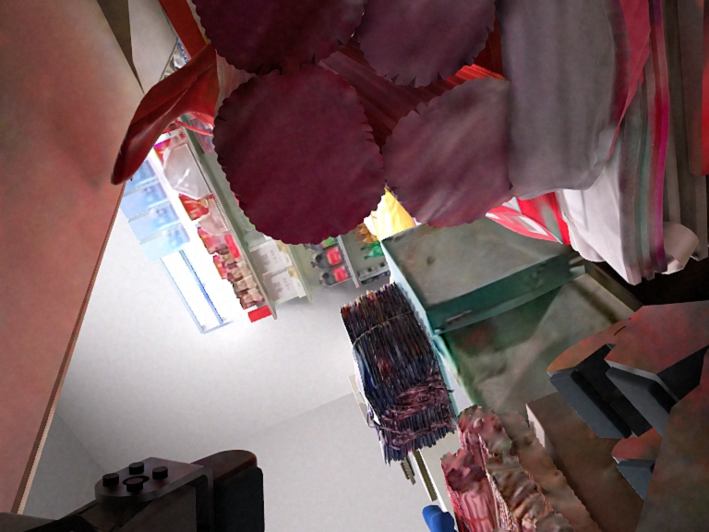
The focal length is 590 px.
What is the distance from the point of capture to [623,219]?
0.257 metres

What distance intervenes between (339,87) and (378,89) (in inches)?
2.47

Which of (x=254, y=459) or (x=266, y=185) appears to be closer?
(x=254, y=459)

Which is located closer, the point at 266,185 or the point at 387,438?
the point at 266,185

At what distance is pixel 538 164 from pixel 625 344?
16.0 cm

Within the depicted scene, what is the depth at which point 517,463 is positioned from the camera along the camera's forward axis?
31.08 inches

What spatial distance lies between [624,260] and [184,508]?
0.712 ft

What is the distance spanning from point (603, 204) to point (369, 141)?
0.111 metres

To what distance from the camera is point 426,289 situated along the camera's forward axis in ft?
4.053

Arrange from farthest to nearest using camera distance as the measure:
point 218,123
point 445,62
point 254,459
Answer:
point 445,62 → point 218,123 → point 254,459

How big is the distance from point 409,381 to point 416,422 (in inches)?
5.00

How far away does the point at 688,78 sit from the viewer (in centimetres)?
25.2

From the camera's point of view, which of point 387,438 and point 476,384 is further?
point 387,438

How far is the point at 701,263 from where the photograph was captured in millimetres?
1127

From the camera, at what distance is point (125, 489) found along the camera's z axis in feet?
0.460

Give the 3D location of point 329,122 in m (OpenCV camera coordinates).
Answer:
(-0.011, -0.060, 0.246)

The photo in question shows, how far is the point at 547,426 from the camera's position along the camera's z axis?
886mm

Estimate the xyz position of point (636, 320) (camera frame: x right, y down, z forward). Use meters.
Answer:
(0.071, 0.014, 0.150)

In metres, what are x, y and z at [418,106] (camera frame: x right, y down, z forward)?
(0.028, -0.070, 0.261)

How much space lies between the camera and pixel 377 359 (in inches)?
49.86

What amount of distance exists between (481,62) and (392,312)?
109.5cm

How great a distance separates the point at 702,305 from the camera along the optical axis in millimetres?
123

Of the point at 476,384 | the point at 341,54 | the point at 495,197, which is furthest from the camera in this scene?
the point at 476,384
